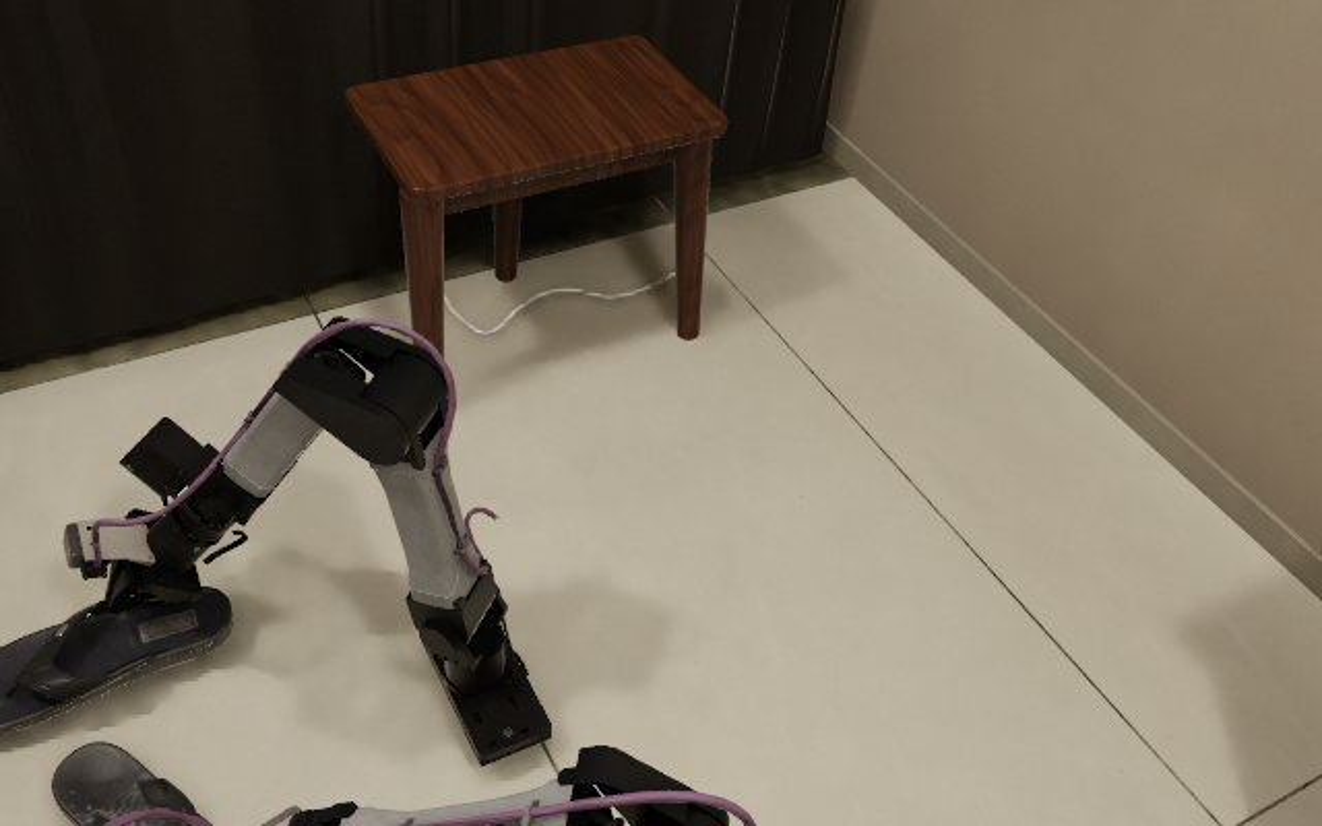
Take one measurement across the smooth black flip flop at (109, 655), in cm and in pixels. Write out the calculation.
Real size ≈ 9.2 cm
Edges: (89, 605), (122, 685)
Size in the image = √((122 − 89)² + (685 − 605)²) = 87 px
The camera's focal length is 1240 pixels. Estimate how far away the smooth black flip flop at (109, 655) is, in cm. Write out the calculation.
Distance = focal length × real size ÷ size in the image = 1240 × 9.2 ÷ 87 = 131.1 cm
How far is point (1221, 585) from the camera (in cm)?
156.4
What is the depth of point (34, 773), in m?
1.25
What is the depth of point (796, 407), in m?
1.74
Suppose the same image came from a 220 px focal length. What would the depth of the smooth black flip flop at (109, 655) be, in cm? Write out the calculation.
Distance = focal length × real size ÷ size in the image = 220 × 9.2 ÷ 87 = 23.3 cm
